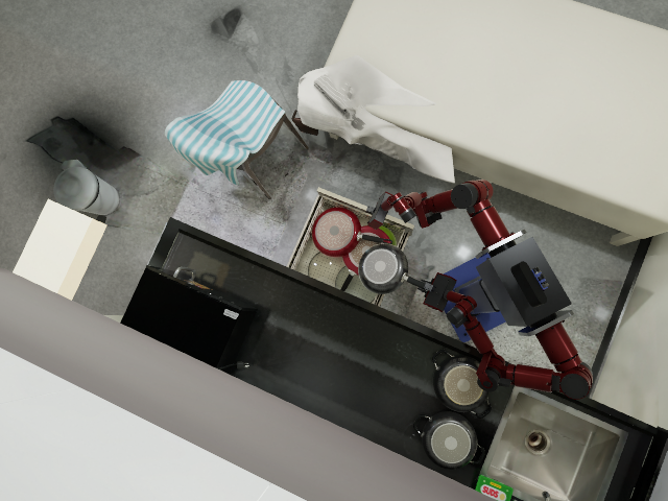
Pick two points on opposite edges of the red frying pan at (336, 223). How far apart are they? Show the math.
Real size ≈ 21.7 cm
Opposite edges: (344, 207), (354, 248)
Size in pixels = √((354 − 344)² + (248 − 207)²) = 42 px
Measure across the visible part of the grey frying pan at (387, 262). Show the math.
Real size ≈ 21.3 cm
Opposite edges: (390, 244), (393, 291)
Size in pixels = √((393 − 390)² + (291 − 244)²) = 47 px
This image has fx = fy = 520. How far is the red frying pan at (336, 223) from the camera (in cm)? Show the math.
Distance from the camera = focal length × real size ÷ size in pixels = 520 × 21.7 ÷ 42 = 268.7 cm
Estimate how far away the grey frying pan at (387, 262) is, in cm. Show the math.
Distance from the camera = focal length × real size ÷ size in pixels = 520 × 21.3 ÷ 47 = 235.7 cm
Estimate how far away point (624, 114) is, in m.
2.510
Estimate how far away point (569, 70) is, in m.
2.567
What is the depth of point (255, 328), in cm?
240.1
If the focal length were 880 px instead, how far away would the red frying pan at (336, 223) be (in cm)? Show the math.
Distance from the camera = focal length × real size ÷ size in pixels = 880 × 21.7 ÷ 42 = 454.7 cm
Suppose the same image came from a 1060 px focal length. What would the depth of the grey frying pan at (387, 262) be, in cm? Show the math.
Distance from the camera = focal length × real size ÷ size in pixels = 1060 × 21.3 ÷ 47 = 480.4 cm
